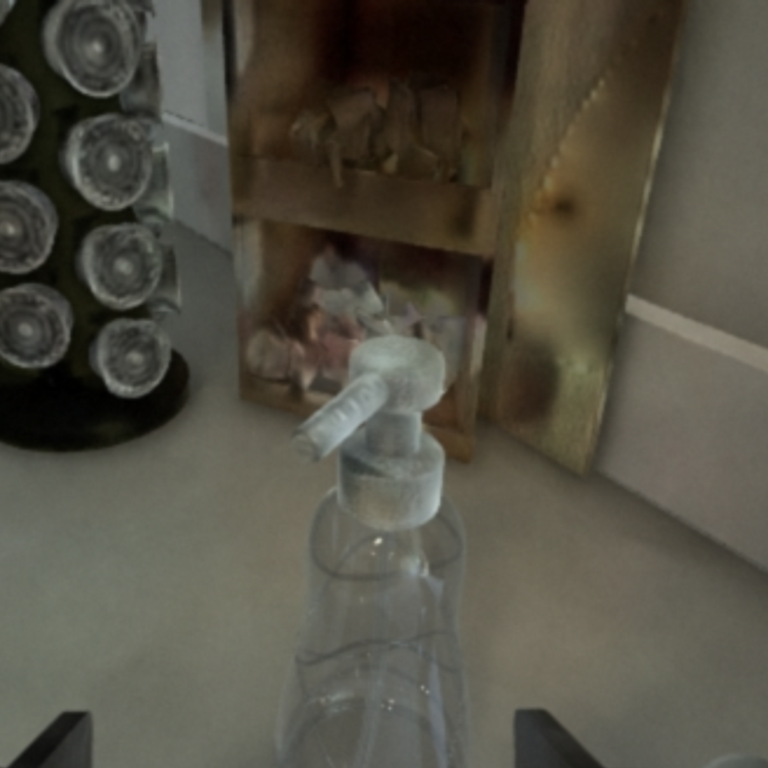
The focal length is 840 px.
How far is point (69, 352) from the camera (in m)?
0.515
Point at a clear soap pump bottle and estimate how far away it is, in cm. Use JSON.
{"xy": [368, 612], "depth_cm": 25.0}
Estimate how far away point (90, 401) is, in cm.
55.5
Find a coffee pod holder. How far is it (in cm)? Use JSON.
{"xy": [85, 87], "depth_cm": 42.8}
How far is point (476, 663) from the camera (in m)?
0.379
